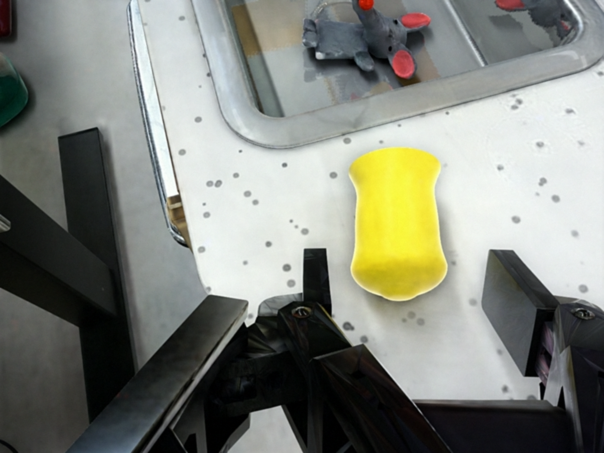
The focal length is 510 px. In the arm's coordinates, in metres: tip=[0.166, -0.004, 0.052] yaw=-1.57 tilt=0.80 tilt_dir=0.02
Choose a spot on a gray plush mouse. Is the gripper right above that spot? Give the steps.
Gray plush mouse: at (341, 43)
Going straight down, the gripper lands at: (393, 291)
Gap right in the picture: about -0.014 m
Gap up in the picture: about 0.175 m
Picture right, in the arm's axes = (cos(yaw), sin(yaw)) = (cos(-1.57), sin(-1.57)) = (0.001, -1.000)
Picture up, in the arm's axes = (-sin(yaw), cos(yaw)) = (1.000, 0.001)
Move = gap right * picture right + gap up * picture up = -0.014 * (0.001, -1.000) + 0.175 * (1.000, 0.001) = (0.175, 0.014) m
Target = tip + move = (0.166, -0.004) + (0.175, 0.014) = (0.341, 0.010) m
Distance to move = sqrt(0.175^2 + 0.014^2) = 0.176 m
Lined up (within 0.02 m)? 0.176 >= 0.02, so no
